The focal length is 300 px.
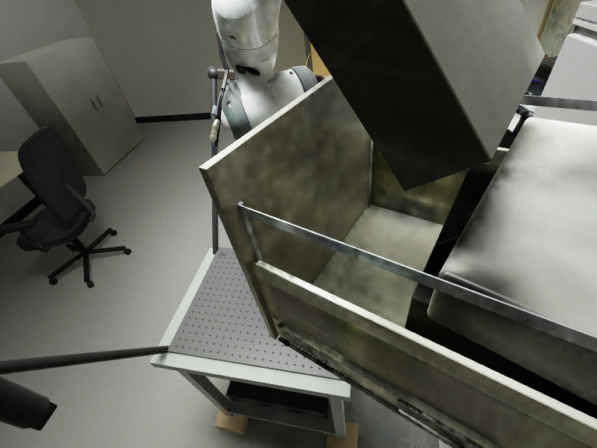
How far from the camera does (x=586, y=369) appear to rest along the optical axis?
0.602 feet

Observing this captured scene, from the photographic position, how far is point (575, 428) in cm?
19.7

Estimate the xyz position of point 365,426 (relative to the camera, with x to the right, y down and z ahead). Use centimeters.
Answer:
(33.1, 99.6, 145.4)

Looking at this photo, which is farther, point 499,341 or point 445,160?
point 499,341

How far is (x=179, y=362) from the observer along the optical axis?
3.135 feet

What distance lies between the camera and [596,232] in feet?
0.73

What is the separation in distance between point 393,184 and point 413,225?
0.286 ft

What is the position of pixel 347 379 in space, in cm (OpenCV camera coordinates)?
(6.5, 20.5, 38.9)

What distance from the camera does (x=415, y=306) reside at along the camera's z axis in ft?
0.92

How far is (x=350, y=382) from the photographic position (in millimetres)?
387

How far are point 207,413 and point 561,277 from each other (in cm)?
182.4

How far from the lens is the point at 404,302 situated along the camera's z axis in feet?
1.48

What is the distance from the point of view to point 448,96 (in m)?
0.17

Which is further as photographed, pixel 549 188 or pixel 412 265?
pixel 412 265

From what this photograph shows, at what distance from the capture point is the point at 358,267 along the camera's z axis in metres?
0.51

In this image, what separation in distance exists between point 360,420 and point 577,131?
1581mm

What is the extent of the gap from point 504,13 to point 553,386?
317 millimetres

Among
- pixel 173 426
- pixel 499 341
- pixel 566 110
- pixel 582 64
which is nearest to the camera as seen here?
pixel 499 341

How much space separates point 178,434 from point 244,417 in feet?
1.23

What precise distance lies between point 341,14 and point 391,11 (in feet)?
0.10

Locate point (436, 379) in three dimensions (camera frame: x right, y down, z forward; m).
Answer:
(0.122, 0.138, 0.262)

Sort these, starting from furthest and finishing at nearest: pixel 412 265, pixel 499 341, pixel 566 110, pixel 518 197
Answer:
pixel 566 110 → pixel 412 265 → pixel 518 197 → pixel 499 341

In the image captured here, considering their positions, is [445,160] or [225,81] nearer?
[445,160]
